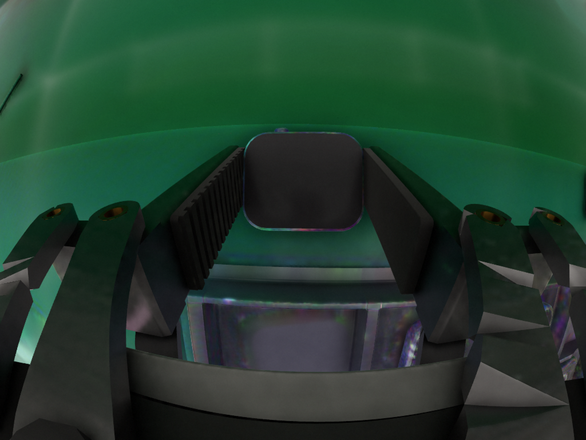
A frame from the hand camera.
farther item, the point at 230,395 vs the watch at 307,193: watch at 307,193
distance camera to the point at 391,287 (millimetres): 116
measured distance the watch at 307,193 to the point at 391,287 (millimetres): 59
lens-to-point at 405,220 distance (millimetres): 57
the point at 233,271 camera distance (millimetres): 124
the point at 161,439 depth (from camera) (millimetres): 15
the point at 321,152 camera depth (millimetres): 101
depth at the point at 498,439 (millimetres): 10
